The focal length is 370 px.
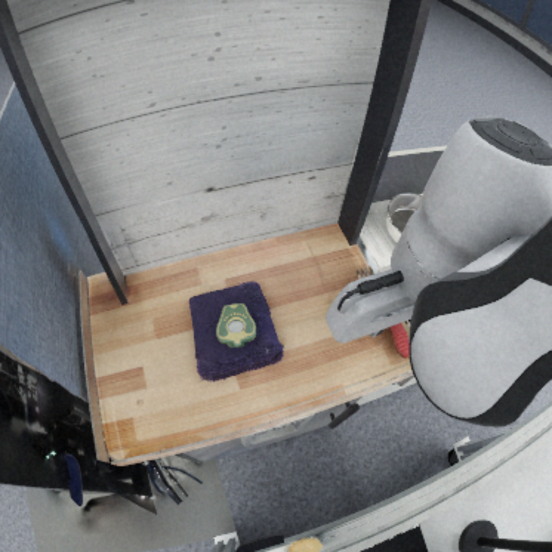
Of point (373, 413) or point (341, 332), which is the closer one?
point (341, 332)

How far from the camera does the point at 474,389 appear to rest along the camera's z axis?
17.2 centimetres

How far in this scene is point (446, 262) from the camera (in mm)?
282

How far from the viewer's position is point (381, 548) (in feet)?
1.036

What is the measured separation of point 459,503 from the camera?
14.64 inches

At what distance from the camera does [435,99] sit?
175.9 cm

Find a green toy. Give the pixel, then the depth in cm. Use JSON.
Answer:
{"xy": [234, 318], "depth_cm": 42.3}

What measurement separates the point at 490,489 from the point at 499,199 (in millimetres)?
395

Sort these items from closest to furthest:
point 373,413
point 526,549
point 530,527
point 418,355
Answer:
point 418,355, point 526,549, point 530,527, point 373,413

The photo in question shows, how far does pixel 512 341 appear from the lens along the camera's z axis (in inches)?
5.92

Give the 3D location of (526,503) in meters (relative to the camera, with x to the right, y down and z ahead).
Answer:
(0.358, 0.306, 0.366)

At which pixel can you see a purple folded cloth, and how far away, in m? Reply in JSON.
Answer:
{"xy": [225, 361], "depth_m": 0.413}

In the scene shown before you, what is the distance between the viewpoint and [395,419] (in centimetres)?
88.1

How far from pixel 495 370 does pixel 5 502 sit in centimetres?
111.1

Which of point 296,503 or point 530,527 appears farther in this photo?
point 296,503

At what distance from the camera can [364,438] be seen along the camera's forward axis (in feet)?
2.796

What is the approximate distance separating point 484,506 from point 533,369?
0.373 metres

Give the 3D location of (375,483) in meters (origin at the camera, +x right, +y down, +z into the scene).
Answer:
(0.254, 0.502, 0.792)

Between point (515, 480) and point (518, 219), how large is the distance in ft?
1.294
